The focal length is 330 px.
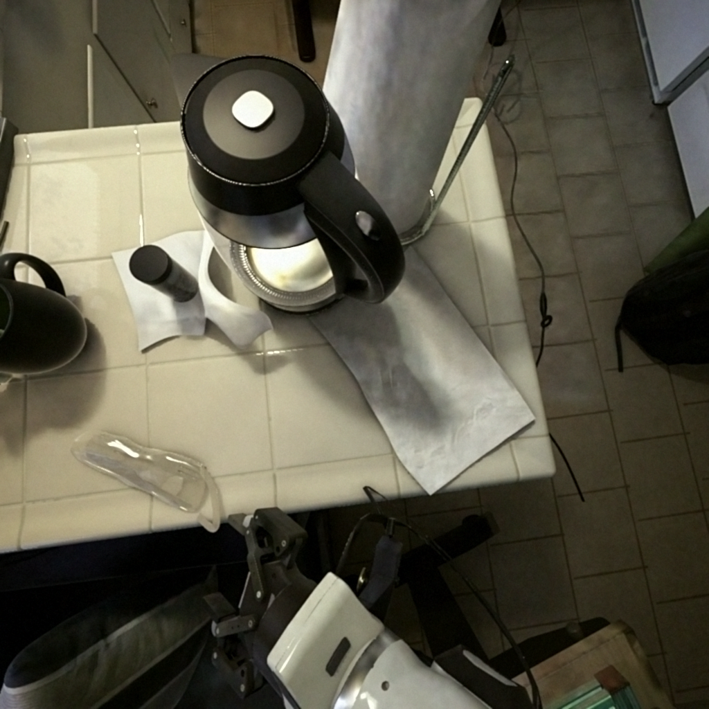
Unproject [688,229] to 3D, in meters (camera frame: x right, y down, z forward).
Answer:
(1.308, -0.489, 1.282)

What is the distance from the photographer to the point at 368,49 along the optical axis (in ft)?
0.757

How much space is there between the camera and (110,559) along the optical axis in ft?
2.261

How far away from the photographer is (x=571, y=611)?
1.264m

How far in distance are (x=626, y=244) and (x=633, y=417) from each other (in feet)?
2.541

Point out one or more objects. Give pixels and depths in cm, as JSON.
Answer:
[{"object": "small shaker jar", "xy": [176, 287], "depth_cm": 39.9}, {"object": "clear packaged utensils", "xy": [176, 475], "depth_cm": 39.6}, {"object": "clear electric kettle", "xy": [277, 136], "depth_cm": 21.5}, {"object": "black mug", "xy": [28, 330], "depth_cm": 34.0}, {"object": "white paper sheet", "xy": [433, 369], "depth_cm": 43.4}, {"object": "metal paper towel rack", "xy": [473, 133], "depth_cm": 28.6}]

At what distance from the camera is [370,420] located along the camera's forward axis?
0.428 metres

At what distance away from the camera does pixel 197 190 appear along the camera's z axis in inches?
9.53

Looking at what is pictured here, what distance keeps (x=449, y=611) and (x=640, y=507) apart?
3.403ft

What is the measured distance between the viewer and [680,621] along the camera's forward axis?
1.269 m

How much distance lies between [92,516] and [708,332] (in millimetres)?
1752

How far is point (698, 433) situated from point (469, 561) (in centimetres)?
111.0

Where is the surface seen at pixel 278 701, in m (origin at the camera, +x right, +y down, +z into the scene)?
(-0.189, 0.866, 0.817)

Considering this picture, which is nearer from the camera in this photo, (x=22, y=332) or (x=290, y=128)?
(x=290, y=128)

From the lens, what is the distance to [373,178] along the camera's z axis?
1.136 ft

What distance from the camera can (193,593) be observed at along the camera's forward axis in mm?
733

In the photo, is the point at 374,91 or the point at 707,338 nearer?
the point at 374,91

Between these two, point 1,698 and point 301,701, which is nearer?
point 301,701
